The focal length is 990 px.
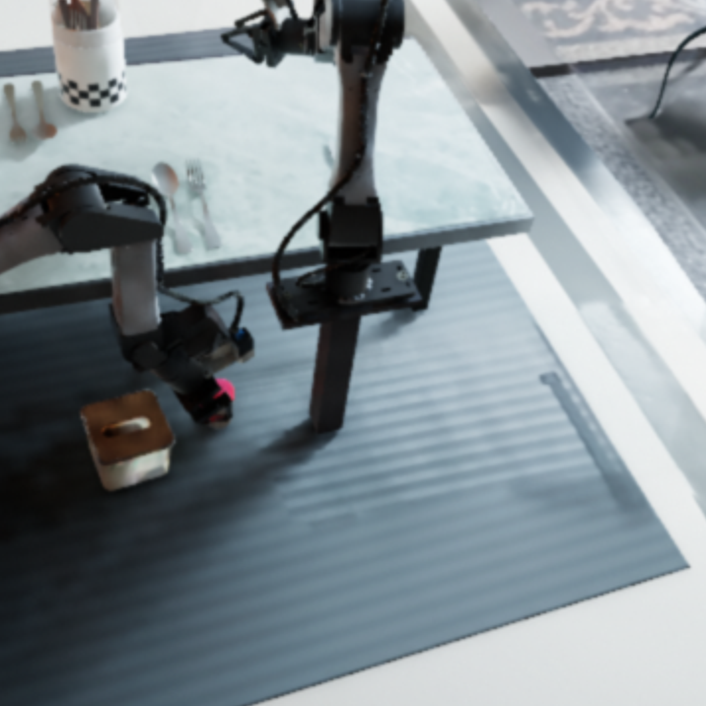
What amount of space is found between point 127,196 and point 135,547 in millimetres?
542

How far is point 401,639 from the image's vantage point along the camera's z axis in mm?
1427

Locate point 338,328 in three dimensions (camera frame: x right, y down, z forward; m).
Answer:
(-0.022, -0.036, 1.442)

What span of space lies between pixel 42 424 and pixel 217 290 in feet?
1.355

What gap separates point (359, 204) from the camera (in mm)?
1308

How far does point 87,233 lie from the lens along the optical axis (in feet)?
3.786

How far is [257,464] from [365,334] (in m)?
0.345

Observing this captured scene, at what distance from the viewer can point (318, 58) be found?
4.761 ft

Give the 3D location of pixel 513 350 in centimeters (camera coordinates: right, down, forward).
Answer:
(29.4, -0.5, 181.2)

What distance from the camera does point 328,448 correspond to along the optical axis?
1.626m

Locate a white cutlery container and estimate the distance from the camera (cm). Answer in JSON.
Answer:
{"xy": [81, 81], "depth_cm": 158.2}

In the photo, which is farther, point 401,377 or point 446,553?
point 401,377

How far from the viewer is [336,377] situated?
153.3 centimetres

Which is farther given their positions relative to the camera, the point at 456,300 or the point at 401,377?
the point at 456,300

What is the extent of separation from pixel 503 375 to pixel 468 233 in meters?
0.323

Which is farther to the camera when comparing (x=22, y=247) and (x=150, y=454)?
(x=150, y=454)

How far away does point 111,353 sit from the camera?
1700 mm

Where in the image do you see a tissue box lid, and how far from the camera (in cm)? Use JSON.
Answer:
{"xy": [103, 415], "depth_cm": 151.6}

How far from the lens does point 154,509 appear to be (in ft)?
4.977
